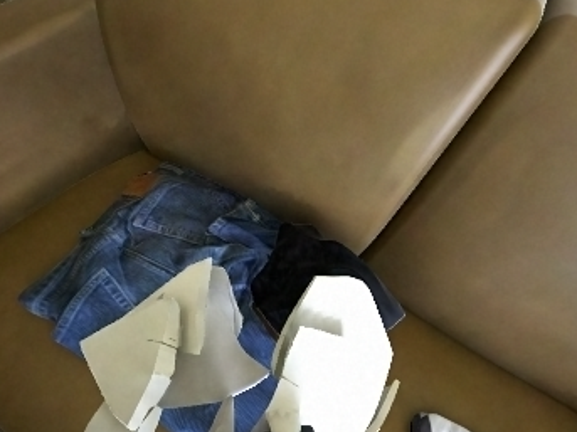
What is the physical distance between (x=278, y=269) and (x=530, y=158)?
33.7 cm

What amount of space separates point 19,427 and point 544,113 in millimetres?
737

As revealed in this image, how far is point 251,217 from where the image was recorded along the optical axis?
1.819ft

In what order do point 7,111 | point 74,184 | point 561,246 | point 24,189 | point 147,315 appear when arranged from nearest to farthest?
point 147,315 → point 561,246 → point 7,111 → point 24,189 → point 74,184

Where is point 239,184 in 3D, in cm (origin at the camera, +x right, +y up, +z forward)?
(-9.8, 6.2, 56.2)

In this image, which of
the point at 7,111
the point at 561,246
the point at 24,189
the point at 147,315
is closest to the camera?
the point at 147,315

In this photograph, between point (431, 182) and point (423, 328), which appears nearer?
point (431, 182)

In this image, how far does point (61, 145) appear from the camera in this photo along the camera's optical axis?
53.8 cm

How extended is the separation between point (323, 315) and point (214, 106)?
391 mm

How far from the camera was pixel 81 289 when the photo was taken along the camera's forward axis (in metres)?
0.405

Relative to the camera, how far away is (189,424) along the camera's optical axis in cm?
36.1

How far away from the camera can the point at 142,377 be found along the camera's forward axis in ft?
0.403

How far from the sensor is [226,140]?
0.486 meters

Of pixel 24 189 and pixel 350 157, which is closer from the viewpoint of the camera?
pixel 350 157

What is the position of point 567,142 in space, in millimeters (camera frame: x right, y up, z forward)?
(280, 74, 294)

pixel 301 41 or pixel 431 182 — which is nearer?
pixel 301 41

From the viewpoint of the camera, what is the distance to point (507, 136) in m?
0.318

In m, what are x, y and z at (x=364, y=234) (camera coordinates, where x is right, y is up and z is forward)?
(0.130, -0.033, 0.497)

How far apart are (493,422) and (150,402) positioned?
0.564 m

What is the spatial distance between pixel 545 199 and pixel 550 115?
0.089m

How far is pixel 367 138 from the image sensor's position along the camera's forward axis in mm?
376

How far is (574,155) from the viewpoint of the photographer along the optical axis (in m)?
0.295

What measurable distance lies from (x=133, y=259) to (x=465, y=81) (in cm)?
51.0
